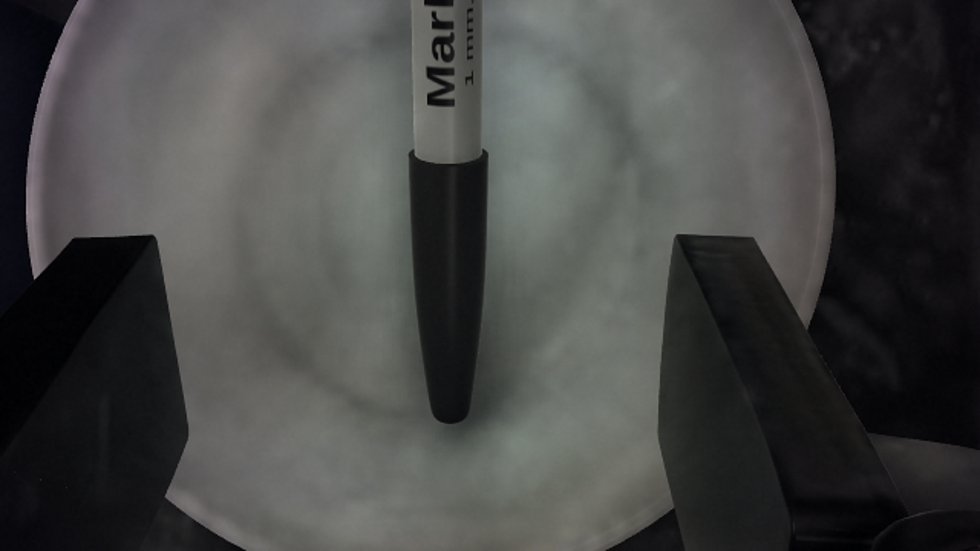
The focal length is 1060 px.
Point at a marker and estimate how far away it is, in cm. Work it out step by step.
Pixel: (440, 100)
Edge pixels: (413, 81), (482, 81)
Span in pixels = 482 - 413 = 69 px
Real span: about 1.1 cm
Depth = focal length * real span / span in pixels = 1060 * 1.1 / 69 = 16.9 cm
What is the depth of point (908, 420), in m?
0.200
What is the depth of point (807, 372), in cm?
7.0
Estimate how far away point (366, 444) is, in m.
0.186
